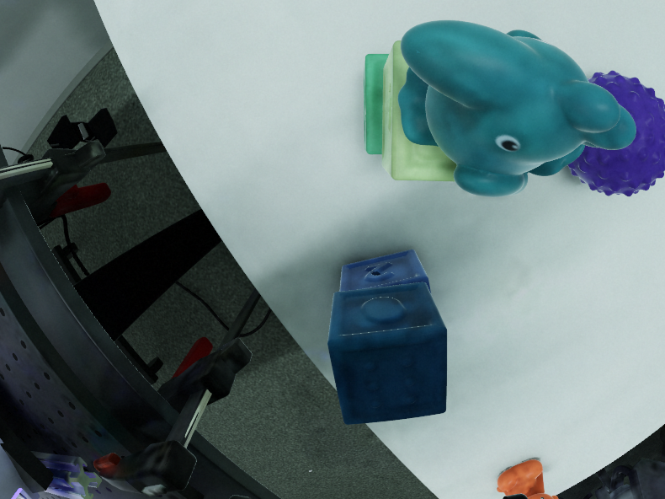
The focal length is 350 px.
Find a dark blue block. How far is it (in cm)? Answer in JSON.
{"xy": [369, 340], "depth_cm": 15.0}
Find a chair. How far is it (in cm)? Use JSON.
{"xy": [656, 481], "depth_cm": 77.7}
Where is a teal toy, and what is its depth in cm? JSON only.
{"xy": [452, 93], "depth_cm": 6.8}
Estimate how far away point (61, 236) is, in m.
0.842
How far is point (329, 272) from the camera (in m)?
0.254
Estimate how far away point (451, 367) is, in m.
0.289
